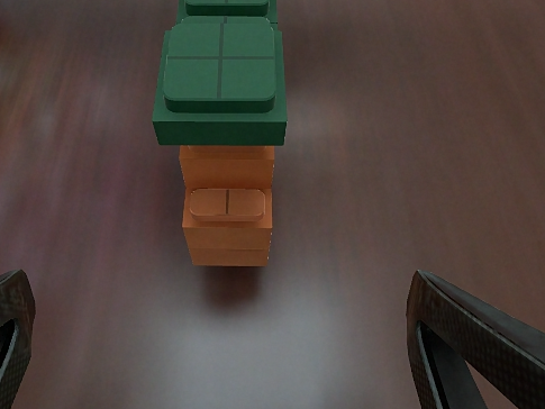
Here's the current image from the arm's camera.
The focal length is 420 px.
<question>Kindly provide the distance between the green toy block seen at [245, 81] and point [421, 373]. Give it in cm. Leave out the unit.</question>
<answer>7.7</answer>
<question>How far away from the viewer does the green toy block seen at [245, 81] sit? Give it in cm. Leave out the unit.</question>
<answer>9.5</answer>
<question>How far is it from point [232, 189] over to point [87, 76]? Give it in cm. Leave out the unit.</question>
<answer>17.5</answer>
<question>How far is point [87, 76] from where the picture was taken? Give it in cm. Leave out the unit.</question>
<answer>26.2</answer>
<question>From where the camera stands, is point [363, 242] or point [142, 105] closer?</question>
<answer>point [363, 242]</answer>
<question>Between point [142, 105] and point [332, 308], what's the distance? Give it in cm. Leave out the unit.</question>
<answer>16.3</answer>
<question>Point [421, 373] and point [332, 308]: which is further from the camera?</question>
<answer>point [332, 308]</answer>
